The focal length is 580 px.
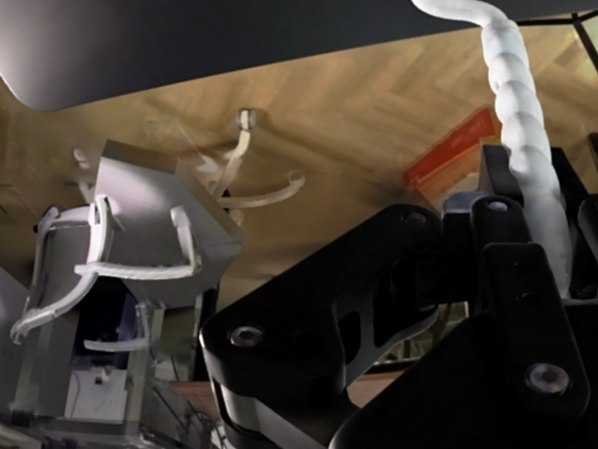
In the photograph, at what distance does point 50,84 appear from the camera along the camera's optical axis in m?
0.777

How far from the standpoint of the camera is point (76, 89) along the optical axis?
782 mm

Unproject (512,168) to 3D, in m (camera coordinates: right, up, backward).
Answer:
(0.054, 0.014, -0.139)

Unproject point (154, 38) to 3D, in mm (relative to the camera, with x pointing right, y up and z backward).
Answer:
(-192, 230, -703)

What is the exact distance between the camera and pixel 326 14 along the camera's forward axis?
2.162ft

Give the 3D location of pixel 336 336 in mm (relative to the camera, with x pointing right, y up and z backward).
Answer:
(5, -18, -90)

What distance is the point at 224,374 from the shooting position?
0.090 meters

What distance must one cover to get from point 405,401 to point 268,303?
0.030 m

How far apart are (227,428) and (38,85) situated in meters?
0.808

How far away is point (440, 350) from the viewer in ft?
0.287

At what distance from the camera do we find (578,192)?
0.421ft

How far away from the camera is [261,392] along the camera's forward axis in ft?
0.290

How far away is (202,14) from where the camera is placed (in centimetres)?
66.9

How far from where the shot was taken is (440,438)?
0.072 m
